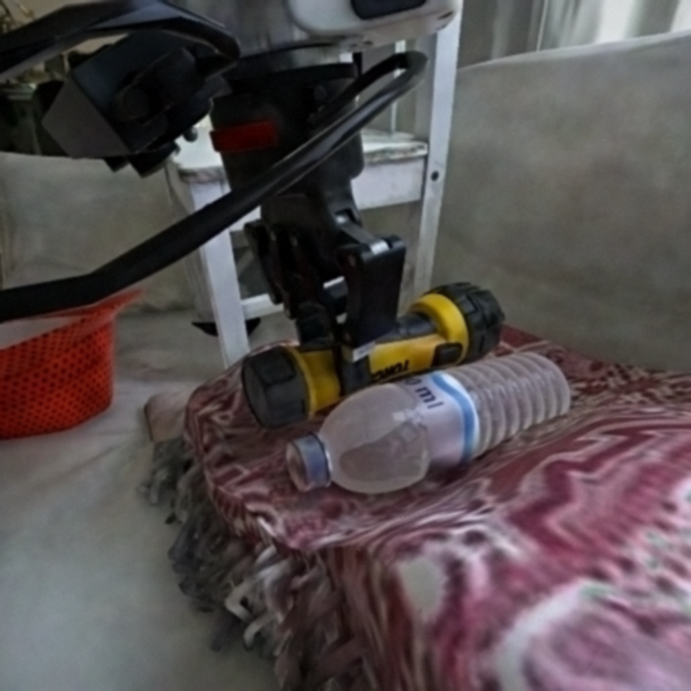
> Based on this photo, what's the distance between the point at 257,166 and the clear plastic bottle near 413,417?
(1) 0.021 m
(2) 0.078 m
(3) 0.041 m
(4) 0.149 m
4
> camera to the clear plastic bottle near 413,417 distance pls
(1) 0.231 m
(2) 0.120 m
(3) 0.062 m
(4) 0.032 m
1
> Estimate the distance between the camera and the point at 675,537.
(1) 0.076 m
(2) 0.121 m
(3) 0.304 m
(4) 0.192 m
2
> What's the spatial distance between the point at 675,537 and the point at 502,633?
(1) 0.067 m
(2) 0.040 m
(3) 0.024 m
(4) 0.014 m
1
